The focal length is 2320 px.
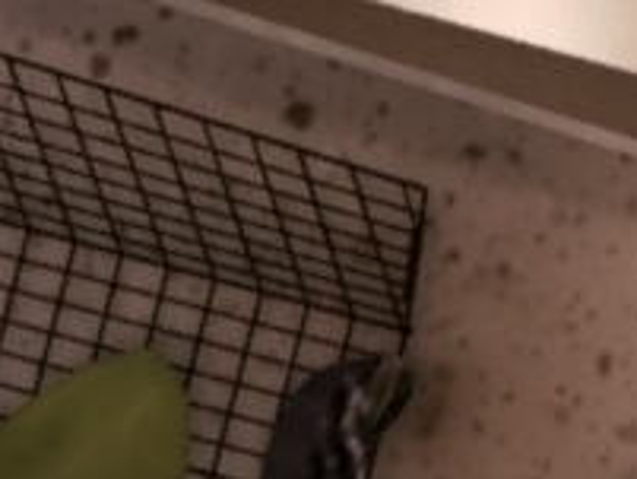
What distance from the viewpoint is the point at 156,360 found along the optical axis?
1392mm

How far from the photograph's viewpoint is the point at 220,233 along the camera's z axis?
1374mm

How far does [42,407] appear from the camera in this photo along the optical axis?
139.9cm

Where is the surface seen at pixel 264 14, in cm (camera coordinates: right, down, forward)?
(-1.3, -5.4, 55.5)

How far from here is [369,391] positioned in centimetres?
137.3

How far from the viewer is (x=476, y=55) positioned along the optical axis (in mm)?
550

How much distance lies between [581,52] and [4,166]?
2.914 ft

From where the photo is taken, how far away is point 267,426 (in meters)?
1.399

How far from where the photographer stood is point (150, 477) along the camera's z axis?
138.5cm

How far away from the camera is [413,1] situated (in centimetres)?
53.2

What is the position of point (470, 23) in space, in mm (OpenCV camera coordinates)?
(35, -50, 531)
